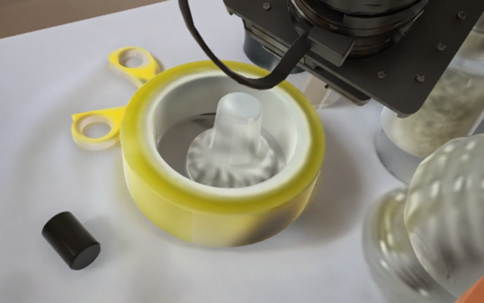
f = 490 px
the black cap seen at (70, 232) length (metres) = 0.030
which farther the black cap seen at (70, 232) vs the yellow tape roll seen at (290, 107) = yellow tape roll
